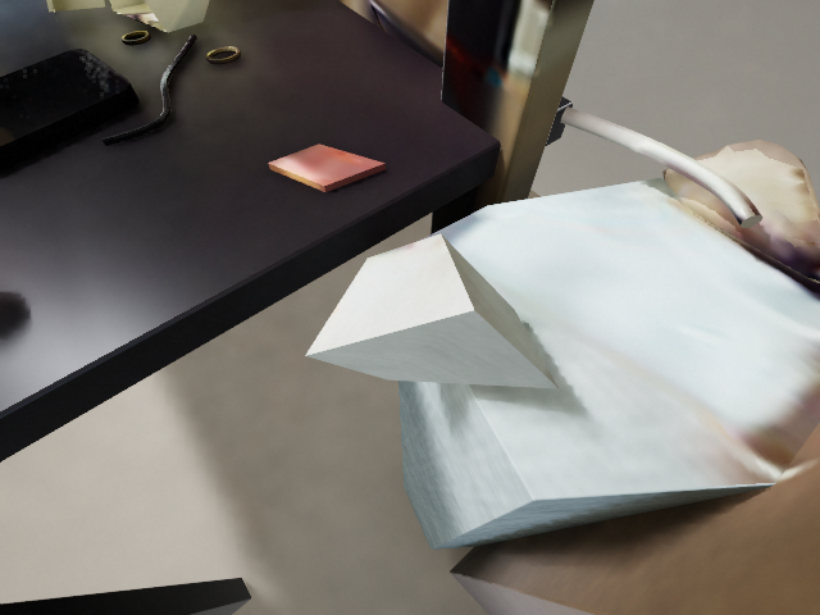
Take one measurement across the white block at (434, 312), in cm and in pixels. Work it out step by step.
Physical span ≈ 5.3 cm
Opposite edges: (431, 381), (438, 234)
Span in the image = √((438 − 431)² + (381 − 234)²) = 147 px
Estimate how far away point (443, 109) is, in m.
0.238
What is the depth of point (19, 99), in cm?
22.2
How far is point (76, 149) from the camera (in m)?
0.217
